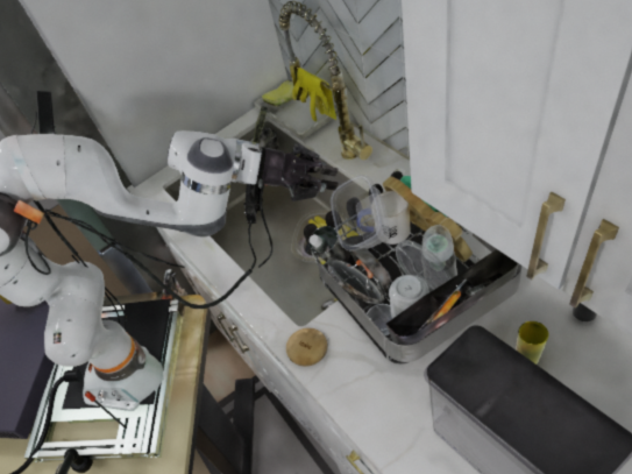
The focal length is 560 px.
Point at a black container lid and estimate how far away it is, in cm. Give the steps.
Pixel: (524, 415)
Endpoints: (503, 441), (555, 378)
Size in the image = sqrt((555 - 503)^2 + (441 - 378)^2) = 82 px
Real size: about 12.8 cm
Depth = focal length * real size / size in the image = 560 * 12.8 / 82 = 87.4 cm
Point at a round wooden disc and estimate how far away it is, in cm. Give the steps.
Pixel: (305, 352)
Endpoints: (286, 347), (328, 347)
Size in the image = 328 - 286 = 42 px
Real size: about 9.5 cm
Depth = focal length * real size / size in the image = 560 * 9.5 / 42 = 126.7 cm
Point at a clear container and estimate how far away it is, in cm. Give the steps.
Pixel: (356, 200)
Endpoints: (334, 219), (385, 206)
Size in the image = sqrt((385 - 334)^2 + (219 - 206)^2) = 53 px
Real size: about 11.3 cm
Depth = focal length * real size / size in the image = 560 * 11.3 / 53 = 119.4 cm
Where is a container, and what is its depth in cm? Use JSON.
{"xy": [467, 437], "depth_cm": 94.6}
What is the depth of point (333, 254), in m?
1.229
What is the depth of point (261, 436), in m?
2.170
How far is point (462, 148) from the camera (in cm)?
78.0
